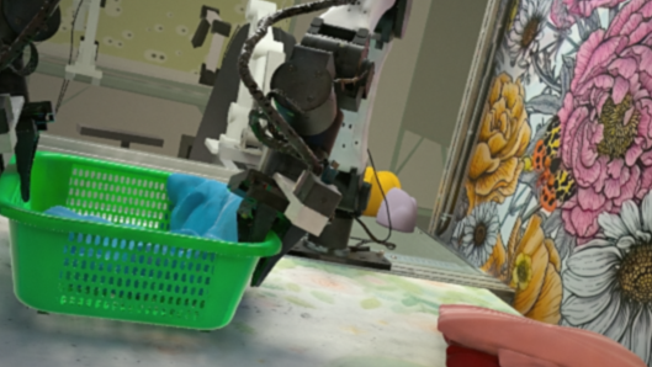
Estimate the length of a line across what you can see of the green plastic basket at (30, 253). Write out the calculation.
Actual size ≈ 22.1 cm
Edge pixels: (8, 228), (258, 259)
Size in pixels = √((258 − 8)² + (259 − 228)²) = 252 px
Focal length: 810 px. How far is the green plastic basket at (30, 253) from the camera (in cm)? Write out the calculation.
Distance = focal length × actual size / size in pixels = 810 × 22.1 / 252 = 71.0 cm
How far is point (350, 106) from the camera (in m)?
0.869
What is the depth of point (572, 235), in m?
1.183
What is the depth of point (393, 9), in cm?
105.7
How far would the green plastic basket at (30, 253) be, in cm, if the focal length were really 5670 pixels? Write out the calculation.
Distance = focal length × actual size / size in pixels = 5670 × 22.1 / 252 = 497.3 cm
